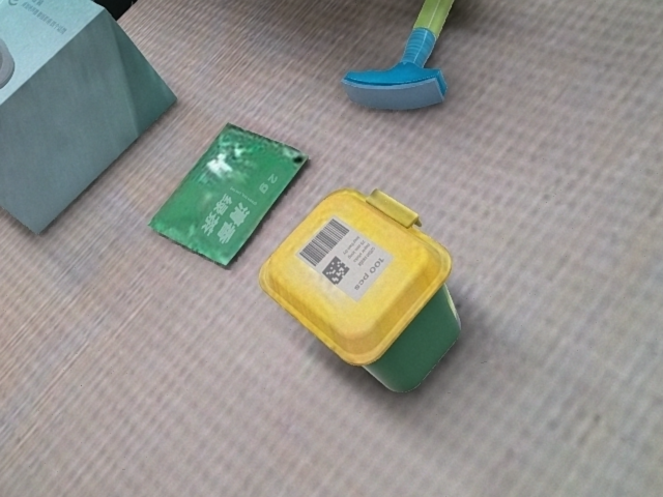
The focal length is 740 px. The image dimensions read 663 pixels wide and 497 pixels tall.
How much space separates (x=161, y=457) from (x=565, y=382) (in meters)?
0.234

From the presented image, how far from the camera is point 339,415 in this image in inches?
15.89

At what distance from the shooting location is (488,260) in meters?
0.419

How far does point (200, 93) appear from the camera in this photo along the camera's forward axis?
611 mm

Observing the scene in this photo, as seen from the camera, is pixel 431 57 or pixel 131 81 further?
pixel 131 81

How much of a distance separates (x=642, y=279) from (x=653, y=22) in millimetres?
186

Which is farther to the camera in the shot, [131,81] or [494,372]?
[131,81]

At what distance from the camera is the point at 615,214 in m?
0.404

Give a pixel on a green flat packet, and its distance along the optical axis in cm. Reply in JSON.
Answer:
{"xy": [222, 210], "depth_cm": 51.4}

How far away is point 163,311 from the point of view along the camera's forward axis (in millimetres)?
496

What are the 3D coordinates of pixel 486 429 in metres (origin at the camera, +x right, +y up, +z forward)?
(0.078, -0.091, 0.368)

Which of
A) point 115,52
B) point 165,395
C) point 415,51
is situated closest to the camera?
point 165,395

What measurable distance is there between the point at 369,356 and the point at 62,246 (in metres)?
0.333

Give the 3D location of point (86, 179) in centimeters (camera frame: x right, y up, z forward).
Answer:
(-19.8, 5.6, 59.5)

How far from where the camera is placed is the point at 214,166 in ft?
1.783

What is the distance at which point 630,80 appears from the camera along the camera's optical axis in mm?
448

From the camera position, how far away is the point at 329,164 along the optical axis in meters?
0.509

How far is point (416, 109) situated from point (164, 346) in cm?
23.3
